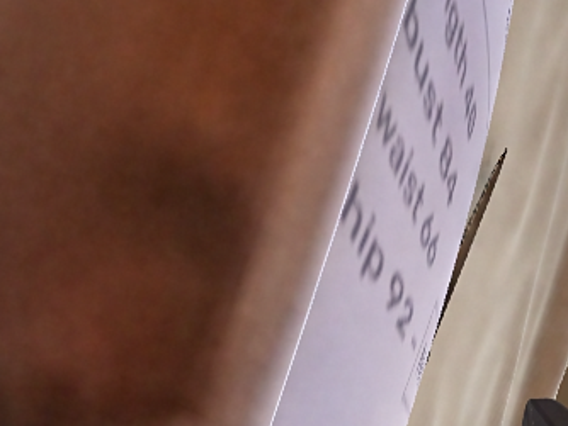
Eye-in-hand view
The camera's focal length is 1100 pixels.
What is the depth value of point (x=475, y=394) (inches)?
Relative to the camera, point (x=475, y=394) sits at a depth of 19.4 inches.

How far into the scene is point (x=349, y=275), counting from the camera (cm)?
In camera coordinates, point (x=349, y=275) has a depth of 12.1 centimetres.

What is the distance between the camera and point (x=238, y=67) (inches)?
Along the camera's viewing axis, point (x=238, y=67) is 3.2 inches out.

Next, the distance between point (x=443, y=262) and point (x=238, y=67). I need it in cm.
The vector from point (x=443, y=262) to point (x=238, y=67) has a length of 8.6 centimetres.

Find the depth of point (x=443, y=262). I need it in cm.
Relative to the camera, point (x=443, y=262) sits at a depth of 16.2 centimetres.

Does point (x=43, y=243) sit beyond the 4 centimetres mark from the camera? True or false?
True

